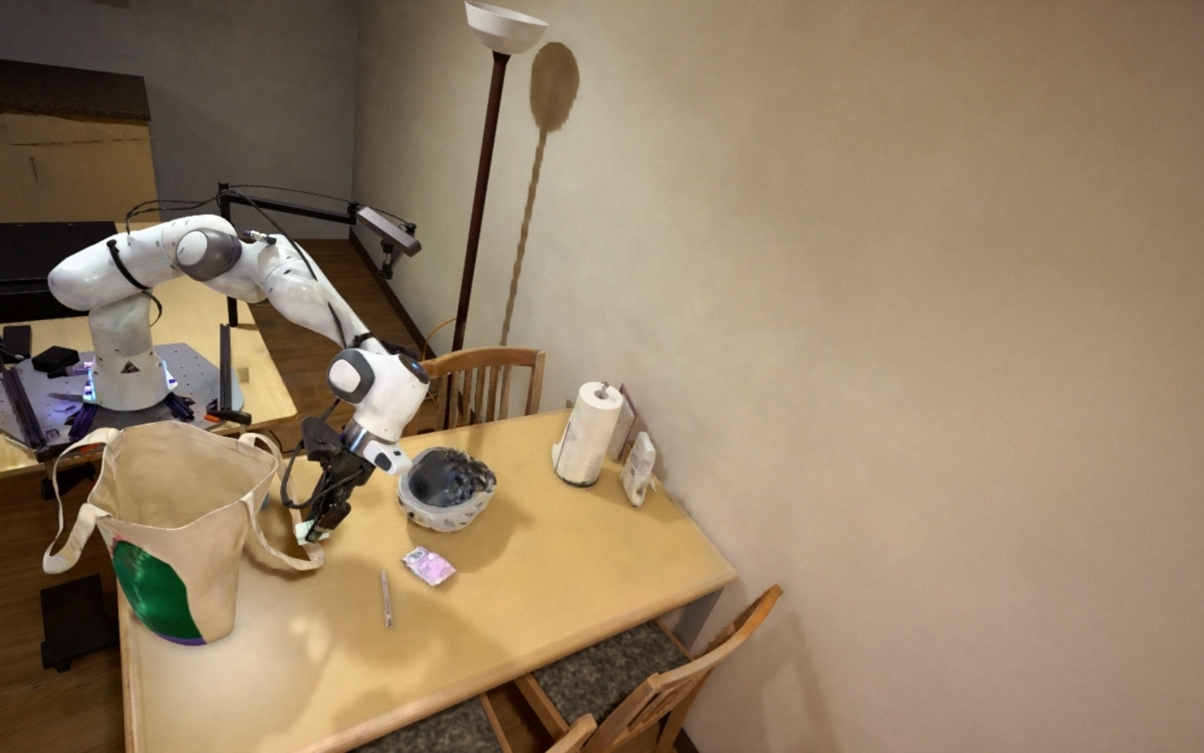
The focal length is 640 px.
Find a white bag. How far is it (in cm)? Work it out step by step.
Location: (637, 469)
Edge pixels: (637, 436), (637, 507)
Apparent span = 507 − 436 = 71 px
Physical span ≈ 20.3 cm
Depth = focal length × physical span / apparent span = 640 × 20.3 / 71 = 183.0 cm
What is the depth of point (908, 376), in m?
1.27
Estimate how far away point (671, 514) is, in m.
1.82
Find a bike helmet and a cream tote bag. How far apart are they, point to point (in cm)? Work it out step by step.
Bike helmet: at (456, 490), depth ≈ 163.7 cm
Cream tote bag: at (176, 496), depth ≈ 127.3 cm
Difference in the image plane ≈ 48.1 cm
Depth difference = 163.7 − 127.3 = 36.4 cm
Straight-line distance = √(difference in the image plane² + depth difference²) = √(48.1² + 36.4²) = 60.3 cm
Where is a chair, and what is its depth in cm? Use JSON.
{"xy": [451, 365], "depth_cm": 202.3}
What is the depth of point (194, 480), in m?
1.26
